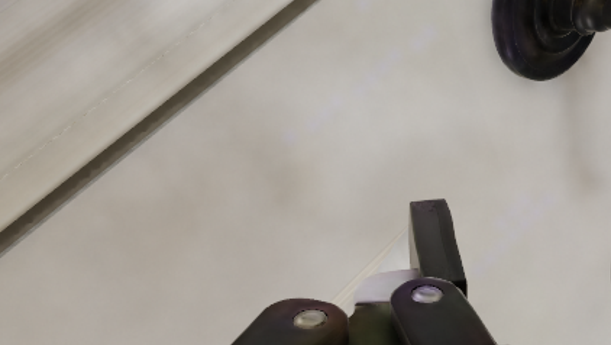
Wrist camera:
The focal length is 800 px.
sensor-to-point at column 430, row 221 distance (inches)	6.0
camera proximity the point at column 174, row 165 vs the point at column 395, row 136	point at column 174, row 165
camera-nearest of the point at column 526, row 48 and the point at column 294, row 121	point at column 294, row 121
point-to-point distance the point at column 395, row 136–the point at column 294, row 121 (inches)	1.9
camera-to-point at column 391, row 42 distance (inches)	11.0
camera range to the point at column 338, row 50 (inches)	10.5
